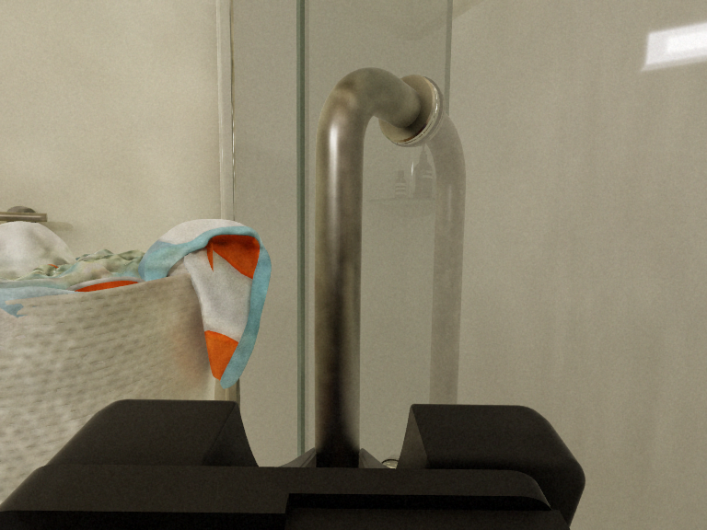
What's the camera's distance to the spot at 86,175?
About 29.5 inches.

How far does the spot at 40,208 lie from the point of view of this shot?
About 27.9 inches.

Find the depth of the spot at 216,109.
About 35.5 inches.

